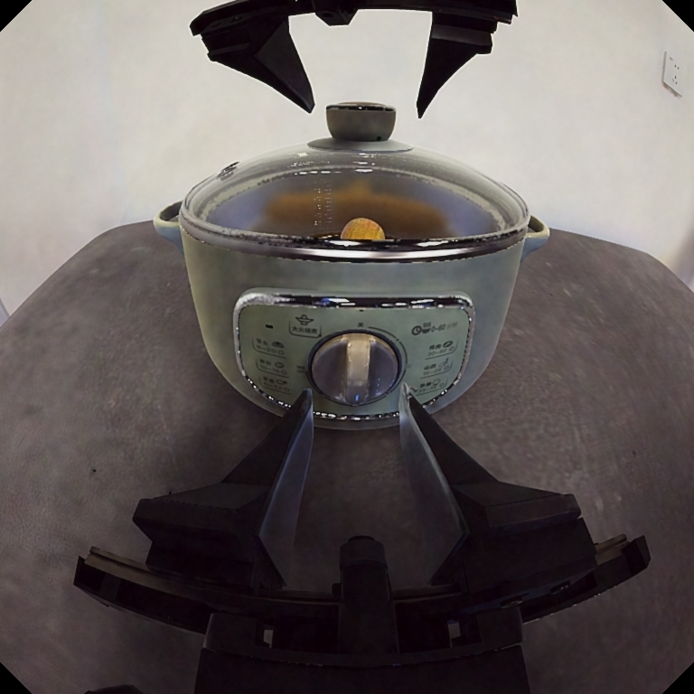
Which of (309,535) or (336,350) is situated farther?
(309,535)

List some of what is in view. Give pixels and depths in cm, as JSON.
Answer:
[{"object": "green electric pot", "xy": [403, 300], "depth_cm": 12.5}, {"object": "clear glass lid", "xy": [297, 206], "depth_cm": 12.9}]

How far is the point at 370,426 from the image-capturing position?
0.608 ft

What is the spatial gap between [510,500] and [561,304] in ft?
1.251

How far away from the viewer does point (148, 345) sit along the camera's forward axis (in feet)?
0.905

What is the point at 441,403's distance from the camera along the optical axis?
0.617 feet

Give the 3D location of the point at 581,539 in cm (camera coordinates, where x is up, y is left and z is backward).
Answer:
(-4.4, -5.4, -5.1)

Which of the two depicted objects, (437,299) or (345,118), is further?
(345,118)

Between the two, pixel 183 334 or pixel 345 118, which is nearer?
pixel 345 118

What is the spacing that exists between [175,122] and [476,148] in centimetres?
55.3

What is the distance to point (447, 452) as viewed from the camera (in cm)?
9.2

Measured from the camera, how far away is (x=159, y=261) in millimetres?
408

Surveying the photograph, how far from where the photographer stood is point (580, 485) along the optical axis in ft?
0.575

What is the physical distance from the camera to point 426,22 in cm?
32.2

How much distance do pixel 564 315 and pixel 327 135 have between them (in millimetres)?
464

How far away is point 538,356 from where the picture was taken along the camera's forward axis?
0.899 ft

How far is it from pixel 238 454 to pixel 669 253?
1108mm

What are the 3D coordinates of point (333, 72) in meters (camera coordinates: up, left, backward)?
(0.449, 0.021, -0.395)
